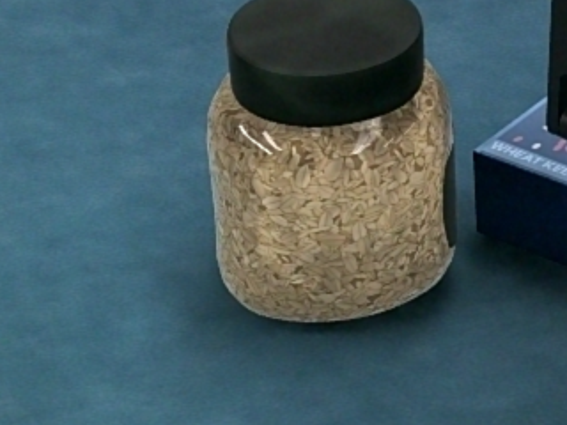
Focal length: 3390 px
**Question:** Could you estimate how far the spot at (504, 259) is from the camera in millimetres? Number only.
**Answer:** 1179

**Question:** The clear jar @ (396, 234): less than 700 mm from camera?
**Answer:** no

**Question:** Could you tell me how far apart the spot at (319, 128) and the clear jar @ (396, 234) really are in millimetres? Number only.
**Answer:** 47

